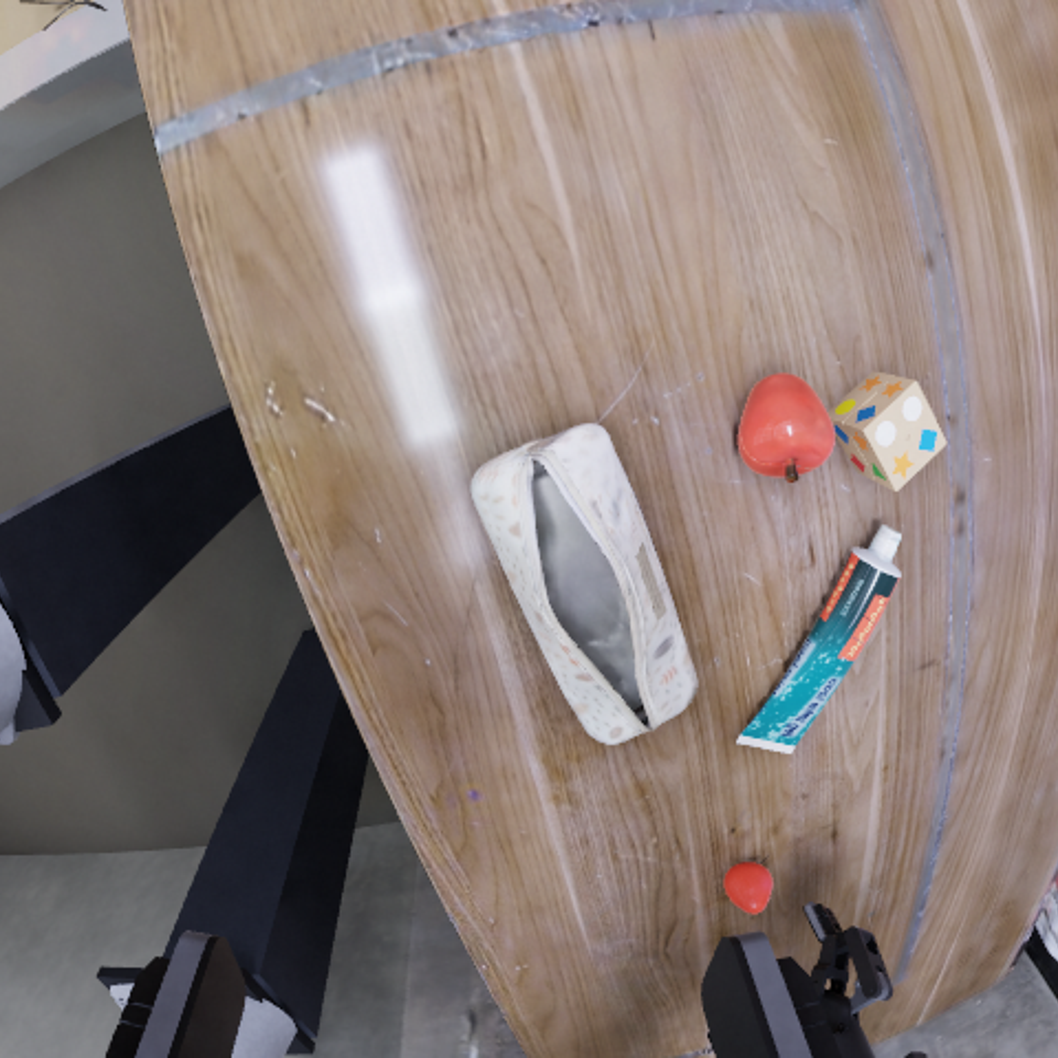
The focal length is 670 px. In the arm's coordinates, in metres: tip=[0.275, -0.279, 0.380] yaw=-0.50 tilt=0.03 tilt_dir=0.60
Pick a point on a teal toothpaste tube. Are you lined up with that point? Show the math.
Teal toothpaste tube: at (796, 699)
Going straight down, the gripper lands at: (467, 489)
Offset right in the picture ~ 0.229 m
Offset up in the picture ~ -0.144 m
Picture right, in the arm's axes = (cos(yaw), sin(yaw)) = (cos(-0.50), sin(-0.50)) = (0.878, -0.479)
Picture up, in the arm's axes = (-sin(yaw), cos(yaw)) = (0.479, 0.878)
Move = offset right * picture right + offset up * picture up = 0.229 * (0.878, -0.479) + (-0.144) * (0.479, 0.878) = (0.132, -0.236) m
Target = tip + move = (0.275, -0.279) + (0.132, -0.236) = (0.407, -0.515) m
Distance to move = sqrt(0.132**2 + (-0.236)**2) = 0.270 m
Lined up (within 0.02 m)? 0.270 >= 0.02, so no
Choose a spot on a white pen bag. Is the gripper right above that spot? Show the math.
White pen bag: at (635, 644)
Going straight down, the gripper lands at: (467, 489)
Offset right in the picture ~ 0.099 m
Offset up in the picture ~ -0.085 m
Picture right, in the arm's axes = (cos(yaw), sin(yaw)) = (cos(-0.50), sin(-0.50)) = (0.878, -0.479)
Picture up, in the arm's axes = (-sin(yaw), cos(yaw)) = (0.479, 0.878)
Move = offset right * picture right + offset up * picture up = 0.099 * (0.878, -0.479) + (-0.085) * (0.479, 0.878) = (0.046, -0.122) m
Target = tip + move = (0.275, -0.279) + (0.046, -0.122) = (0.321, -0.401) m
Distance to move = sqrt(0.046**2 + (-0.122)**2) = 0.130 m
Lined up (within 0.02 m)? 0.130 >= 0.02, so no
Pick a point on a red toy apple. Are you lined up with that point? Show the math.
Red toy apple: at (776, 422)
Going straight down, the gripper lands at: (467, 489)
Offset right in the picture ~ 0.164 m
Offset up in the picture ~ 0.052 m
Picture right, in the arm's axes = (cos(yaw), sin(yaw)) = (cos(-0.50), sin(-0.50)) = (0.878, -0.479)
Picture up, in the arm's axes = (-sin(yaw), cos(yaw)) = (0.479, 0.878)
Move = offset right * picture right + offset up * picture up = 0.164 * (0.878, -0.479) + 0.052 * (0.479, 0.878) = (0.169, -0.033) m
Target = tip + move = (0.275, -0.279) + (0.169, -0.033) = (0.444, -0.312) m
Distance to move = sqrt(0.169**2 + (-0.033)**2) = 0.172 m
Lined up (within 0.02 m)? 0.172 >= 0.02, so no
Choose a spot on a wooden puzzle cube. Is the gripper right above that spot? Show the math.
Wooden puzzle cube: at (895, 408)
Going straight down, the gripper lands at: (467, 489)
Offset right in the picture ~ 0.247 m
Offset up in the picture ~ 0.063 m
Picture right, in the arm's axes = (cos(yaw), sin(yaw)) = (cos(-0.50), sin(-0.50)) = (0.878, -0.479)
Picture up, in the arm's axes = (-sin(yaw), cos(yaw)) = (0.479, 0.878)
Move = offset right * picture right + offset up * picture up = 0.247 * (0.878, -0.479) + 0.063 * (0.479, 0.878) = (0.247, -0.063) m
Target = tip + move = (0.275, -0.279) + (0.247, -0.063) = (0.522, -0.342) m
Distance to move = sqrt(0.247**2 + (-0.063)**2) = 0.255 m
Lined up (within 0.02 m)? 0.255 >= 0.02, so no
